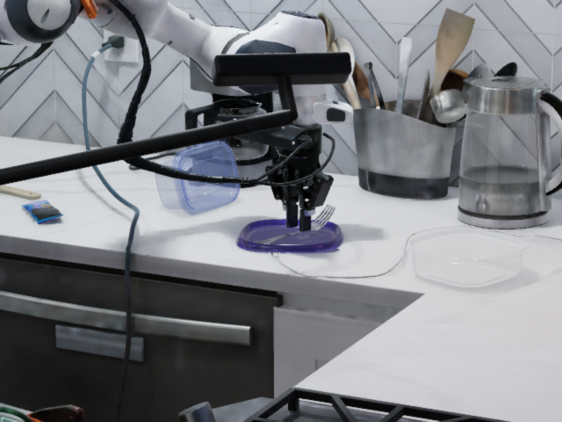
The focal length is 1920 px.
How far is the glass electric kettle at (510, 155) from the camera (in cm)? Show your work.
Physical size ≈ 23.6 cm
Edges: (510, 76), (510, 215)
Size in the image = 215 - 76 = 139 px
Distance from the camera = focal length × physical size / size in the image = 1920 × 23.6 / 139 = 326.0 cm
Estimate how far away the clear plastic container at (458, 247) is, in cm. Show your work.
Physical size ≈ 16.8 cm
Edges: (412, 258), (522, 258)
Size in the image = 522 - 412 = 110 px
Distance from the camera = focal length × physical size / size in the image = 1920 × 16.8 / 110 = 293.2 cm
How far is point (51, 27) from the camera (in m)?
2.811
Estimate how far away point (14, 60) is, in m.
3.903
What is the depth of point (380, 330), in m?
2.709
